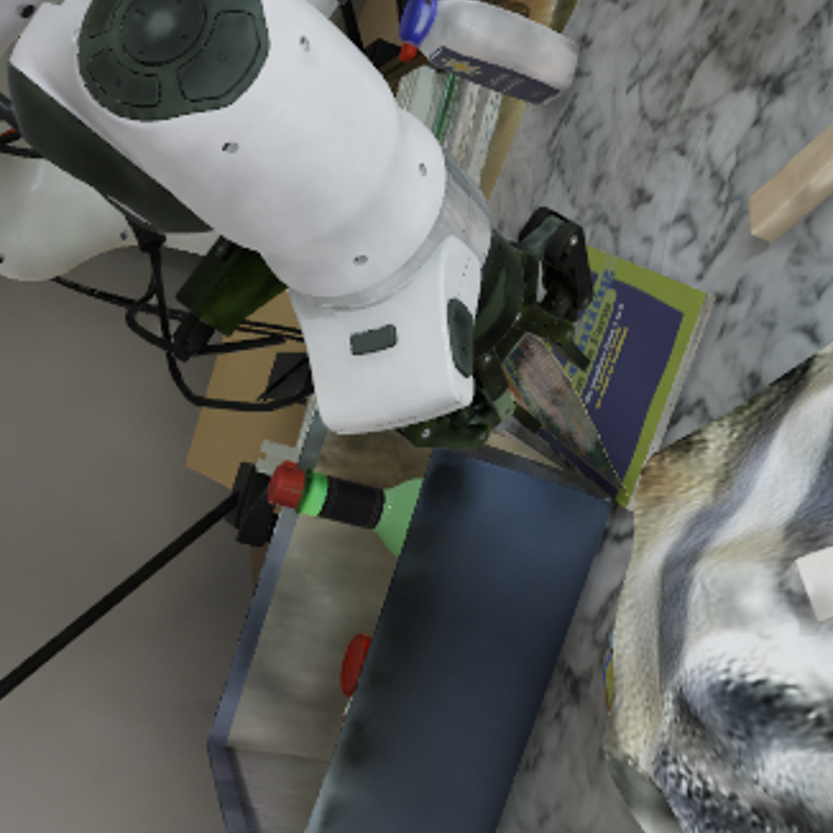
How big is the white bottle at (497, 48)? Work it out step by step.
Real size: about 11.8 cm
Endpoints: (432, 24), (574, 78)
Size in pixels = sqrt((574 - 432)^2 + (78 - 24)^2) = 152 px
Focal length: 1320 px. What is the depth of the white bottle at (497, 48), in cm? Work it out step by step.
Depth = focal length * real size / size in pixels = 1320 * 11.8 / 152 = 102.5 cm
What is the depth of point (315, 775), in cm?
99.8
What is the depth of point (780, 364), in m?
0.665
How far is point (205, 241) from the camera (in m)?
1.207
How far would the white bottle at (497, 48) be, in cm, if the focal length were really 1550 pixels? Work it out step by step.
Depth = focal length * real size / size in pixels = 1550 * 11.8 / 152 = 120.3 cm
